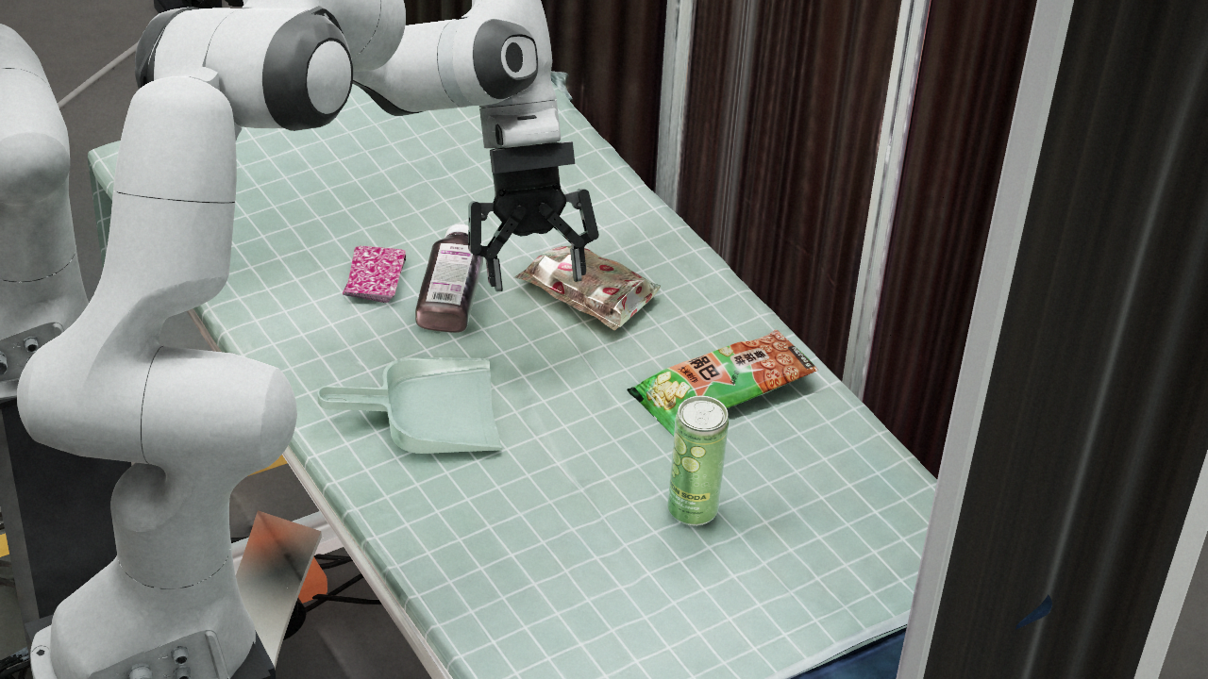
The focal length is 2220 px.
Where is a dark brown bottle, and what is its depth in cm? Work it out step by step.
Location: (439, 283)
Endpoints: (424, 276), (476, 289)
Size in pixels = √((476 - 424)² + (289 - 276)²) = 54 px
Physical size ≈ 6.4 cm
Distance = focal length × physical size / size in pixels = 2220 × 6.4 / 54 = 263.1 cm
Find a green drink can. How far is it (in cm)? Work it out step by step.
Location: (687, 489)
Endpoints: (671, 458), (723, 463)
Size in pixels = √((723 - 671)² + (463 - 458)²) = 52 px
Physical size ≈ 5.6 cm
Distance = focal length × physical size / size in pixels = 2220 × 5.6 / 52 = 239.1 cm
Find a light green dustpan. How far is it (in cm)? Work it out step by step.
Location: (459, 387)
Endpoints: (328, 409), (491, 402)
Size in pixels = √((491 - 328)² + (409 - 402)²) = 163 px
Physical size ≈ 19.2 cm
Distance = focal length × physical size / size in pixels = 2220 × 19.2 / 163 = 261.5 cm
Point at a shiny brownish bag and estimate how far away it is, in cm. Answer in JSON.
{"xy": [607, 290], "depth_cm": 266.7}
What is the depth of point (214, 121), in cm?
199.0
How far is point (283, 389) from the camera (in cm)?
202.6
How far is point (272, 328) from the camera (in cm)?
263.7
